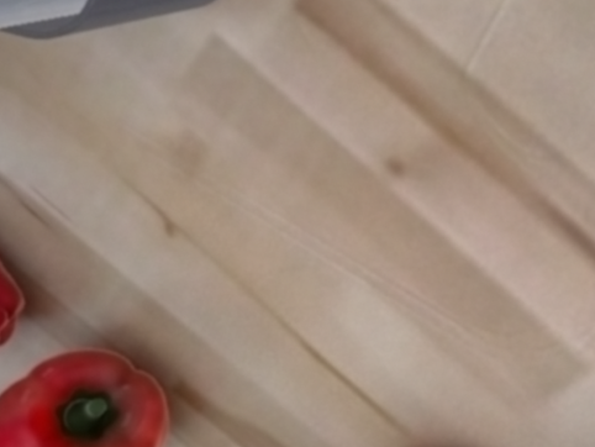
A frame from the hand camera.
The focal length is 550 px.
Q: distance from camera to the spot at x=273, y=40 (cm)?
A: 22.9cm
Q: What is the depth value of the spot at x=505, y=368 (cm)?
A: 23.7cm
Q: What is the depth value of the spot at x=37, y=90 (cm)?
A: 28.6cm
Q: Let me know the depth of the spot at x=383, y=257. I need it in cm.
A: 24.3cm
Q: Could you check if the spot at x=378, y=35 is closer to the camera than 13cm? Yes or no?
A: no
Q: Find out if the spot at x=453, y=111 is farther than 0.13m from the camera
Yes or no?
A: yes
